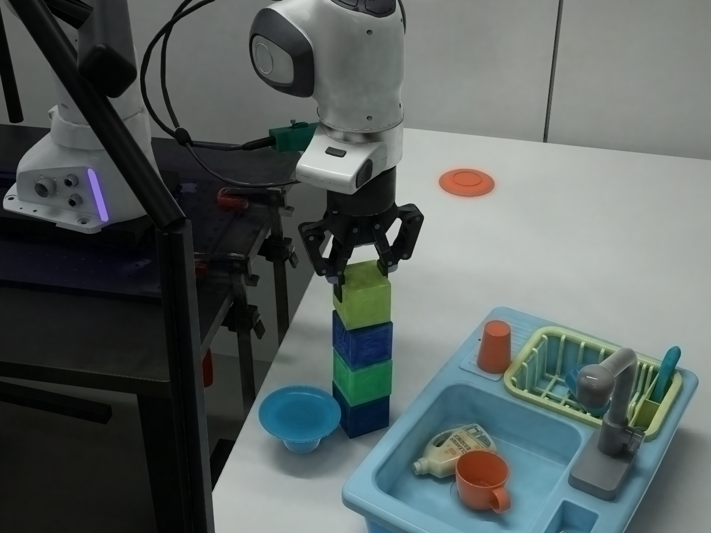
Q1. i need the depth for the spot at (x=269, y=88)
Report lengths in meters.
A1. 1.9m.

Q2. Please determine how far apart the orange plate @ (x=483, y=185) and the orange container @ (x=475, y=474) are. Report lengths in meters.
A2. 0.7m.

Q3. From the camera, how far is the light yellow green drying rack @ (x=551, y=406) (meters)?
A3. 1.1m.

Q4. How far do you reckon the light yellow green drying rack @ (x=551, y=406) is from the blue container @ (x=320, y=416) (meters)?
A4. 0.3m.

